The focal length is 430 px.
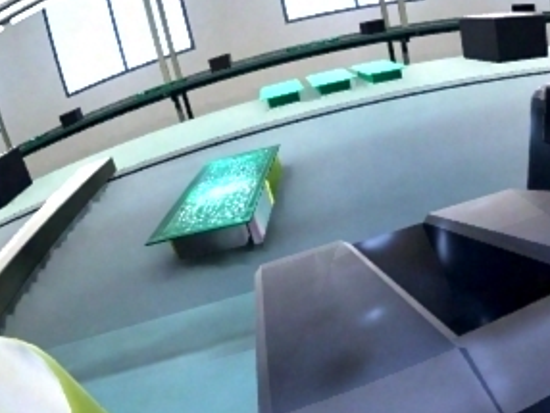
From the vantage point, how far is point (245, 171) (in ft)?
1.274

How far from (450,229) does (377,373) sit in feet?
0.188

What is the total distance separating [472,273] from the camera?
0.084 m

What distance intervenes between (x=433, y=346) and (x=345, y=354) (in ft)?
0.038

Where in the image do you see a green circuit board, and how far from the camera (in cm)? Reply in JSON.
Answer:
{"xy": [250, 179], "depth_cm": 36.3}

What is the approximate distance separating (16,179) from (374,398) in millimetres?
1034

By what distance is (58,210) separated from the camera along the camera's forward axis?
47.4cm

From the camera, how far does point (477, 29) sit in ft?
2.545

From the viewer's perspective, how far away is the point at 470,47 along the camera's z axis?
830 mm

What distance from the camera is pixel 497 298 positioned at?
0.074m

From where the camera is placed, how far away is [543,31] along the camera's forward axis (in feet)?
2.358

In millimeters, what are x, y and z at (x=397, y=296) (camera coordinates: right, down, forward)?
(18, 14, 61)

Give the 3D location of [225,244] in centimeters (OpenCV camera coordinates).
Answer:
(-3.5, 2.7, 30.4)

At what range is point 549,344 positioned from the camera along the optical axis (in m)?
0.038
